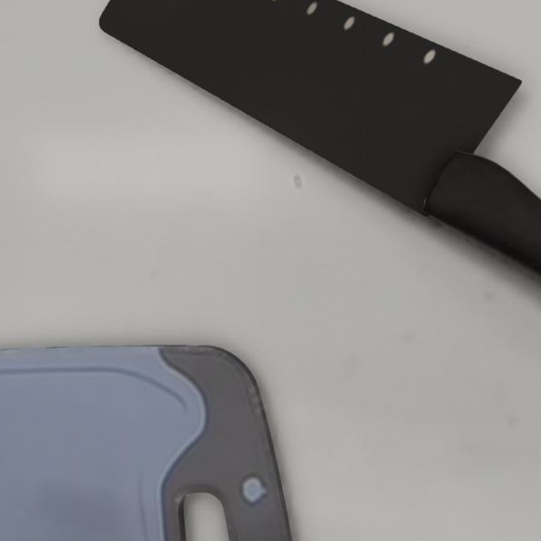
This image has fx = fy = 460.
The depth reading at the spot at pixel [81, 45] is twenty-two centimetres.
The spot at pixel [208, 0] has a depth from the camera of twenty centimetres.
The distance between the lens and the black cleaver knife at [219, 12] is twenty centimetres.
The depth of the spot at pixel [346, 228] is eighteen centimetres.
